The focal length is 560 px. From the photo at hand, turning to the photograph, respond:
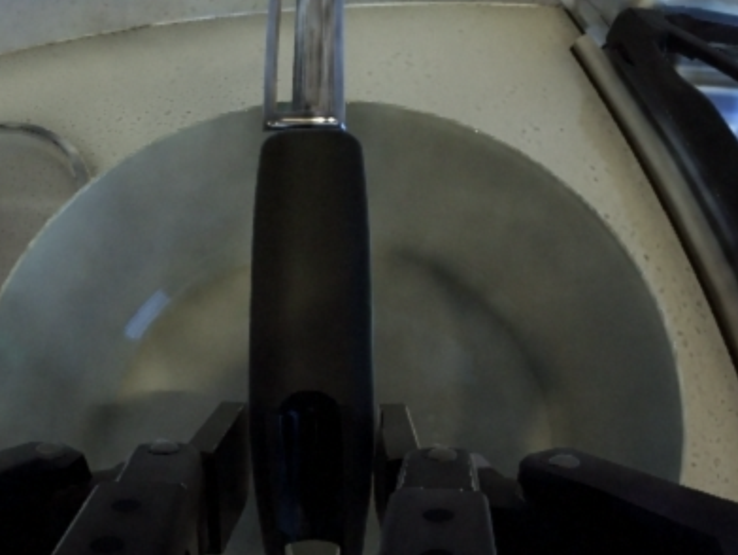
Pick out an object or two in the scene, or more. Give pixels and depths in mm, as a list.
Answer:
- cast iron stove grate [710,138]: 211 mm

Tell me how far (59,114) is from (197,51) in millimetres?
86

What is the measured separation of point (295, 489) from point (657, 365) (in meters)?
0.094

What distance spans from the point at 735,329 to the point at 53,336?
251 millimetres

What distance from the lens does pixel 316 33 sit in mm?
140

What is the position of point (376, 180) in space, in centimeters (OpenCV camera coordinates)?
(0.3, -3.3, 19.1)

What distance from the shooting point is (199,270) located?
20.0 cm

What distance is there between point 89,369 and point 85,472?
0.331 feet

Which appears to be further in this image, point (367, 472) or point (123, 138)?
point (123, 138)

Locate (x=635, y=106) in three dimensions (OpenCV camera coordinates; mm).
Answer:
(141, -89, 264)

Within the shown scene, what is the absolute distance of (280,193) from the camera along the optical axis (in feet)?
0.401

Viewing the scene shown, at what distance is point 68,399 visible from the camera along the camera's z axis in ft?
0.508

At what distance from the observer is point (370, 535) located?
0.157 meters

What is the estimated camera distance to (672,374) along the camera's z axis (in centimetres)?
12.3

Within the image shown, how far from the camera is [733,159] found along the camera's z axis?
0.200 m

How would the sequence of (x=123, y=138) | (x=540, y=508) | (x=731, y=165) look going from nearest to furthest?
(x=540, y=508), (x=731, y=165), (x=123, y=138)

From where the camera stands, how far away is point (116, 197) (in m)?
0.157

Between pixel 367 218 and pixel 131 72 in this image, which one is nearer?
pixel 367 218
